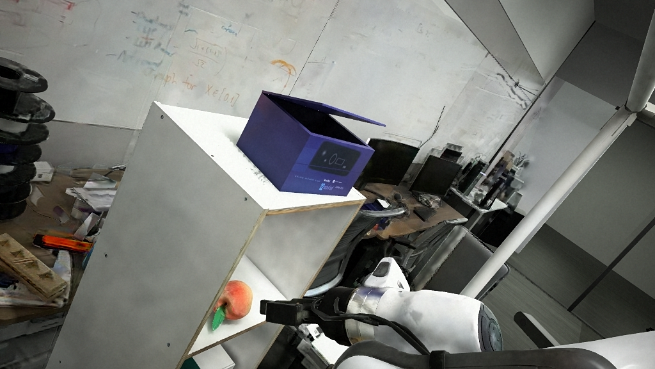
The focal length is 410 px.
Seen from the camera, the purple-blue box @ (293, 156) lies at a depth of 62.5 centimetres.
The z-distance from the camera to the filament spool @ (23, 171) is 120.3 centimetres.
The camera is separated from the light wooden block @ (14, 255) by 108.1 centimetres.
